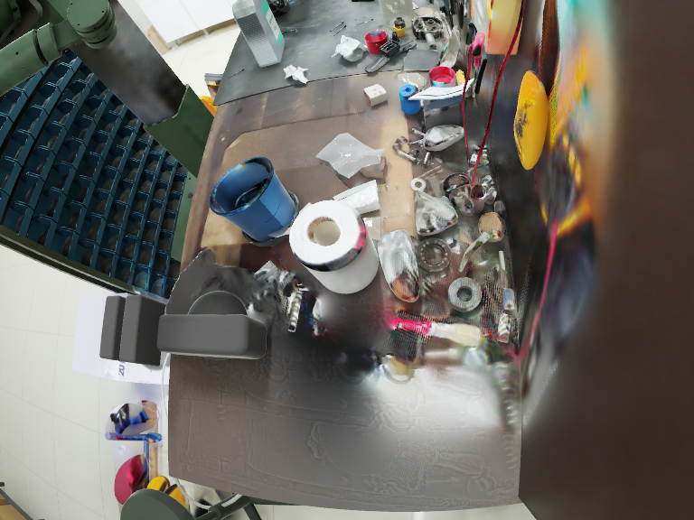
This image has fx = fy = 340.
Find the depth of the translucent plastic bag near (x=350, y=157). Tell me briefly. It's 58.9 centimeters away.
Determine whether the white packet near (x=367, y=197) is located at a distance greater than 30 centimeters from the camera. yes
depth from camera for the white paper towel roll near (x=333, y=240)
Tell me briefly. Roughly 50.1 centimeters from the viewpoint.
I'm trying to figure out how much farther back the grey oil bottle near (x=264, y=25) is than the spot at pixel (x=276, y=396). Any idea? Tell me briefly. by 16.0 centimeters
